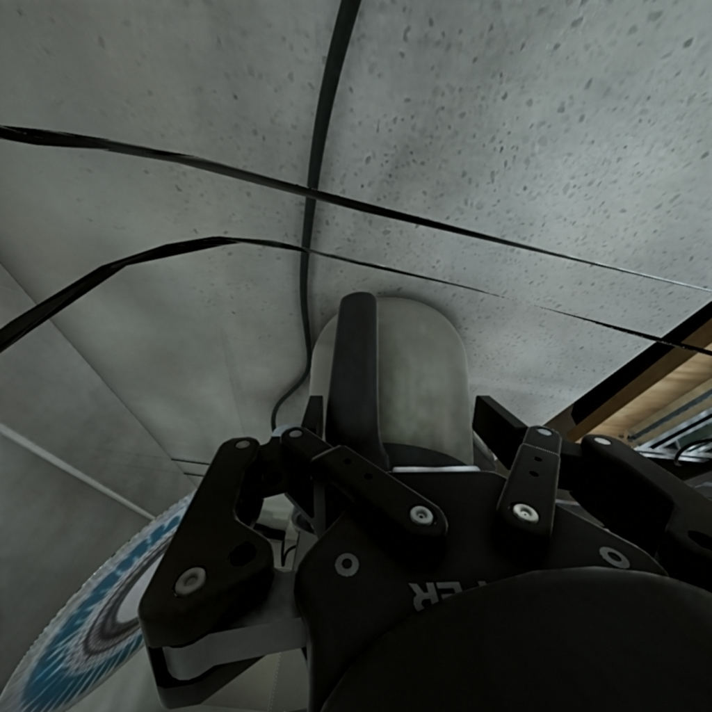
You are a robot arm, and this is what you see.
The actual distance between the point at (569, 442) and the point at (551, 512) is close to 62 mm.
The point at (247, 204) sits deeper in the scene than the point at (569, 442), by 92 mm.
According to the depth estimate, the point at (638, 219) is 194 mm from the camera.
